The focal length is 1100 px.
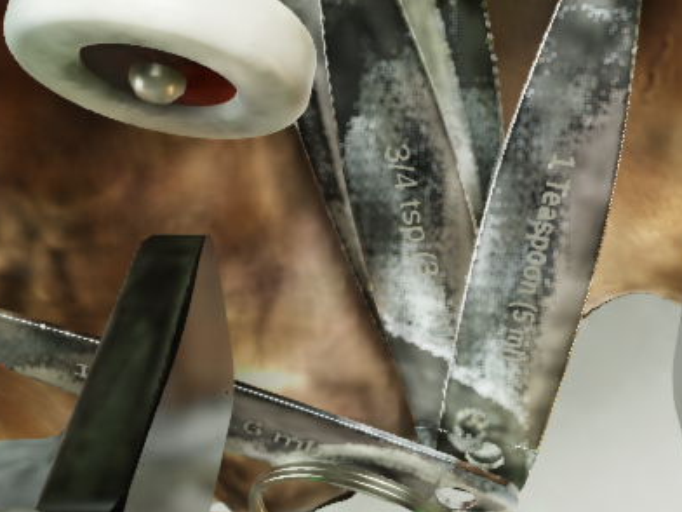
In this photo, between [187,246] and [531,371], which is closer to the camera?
[187,246]

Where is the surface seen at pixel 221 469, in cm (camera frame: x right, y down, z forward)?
(-1.7, 3.0, 15.7)

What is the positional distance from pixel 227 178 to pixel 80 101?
0.148 ft

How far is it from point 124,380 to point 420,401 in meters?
0.057

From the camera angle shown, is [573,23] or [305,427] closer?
[573,23]

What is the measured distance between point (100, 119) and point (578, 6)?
0.173ft

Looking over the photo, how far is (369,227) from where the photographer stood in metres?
0.124

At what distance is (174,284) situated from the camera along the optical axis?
101 millimetres

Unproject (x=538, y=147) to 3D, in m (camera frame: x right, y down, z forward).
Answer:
(0.021, -0.011, 0.114)

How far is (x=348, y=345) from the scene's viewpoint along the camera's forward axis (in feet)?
0.483

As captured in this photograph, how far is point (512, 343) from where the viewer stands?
12.9 cm

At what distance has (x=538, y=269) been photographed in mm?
123

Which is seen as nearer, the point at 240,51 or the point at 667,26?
the point at 240,51

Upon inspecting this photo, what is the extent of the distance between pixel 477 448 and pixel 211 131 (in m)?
0.072

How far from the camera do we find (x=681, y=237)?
127 millimetres

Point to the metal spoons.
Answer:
(423, 213)

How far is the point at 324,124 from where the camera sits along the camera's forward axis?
0.124 metres

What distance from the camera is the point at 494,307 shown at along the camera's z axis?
12.7 centimetres
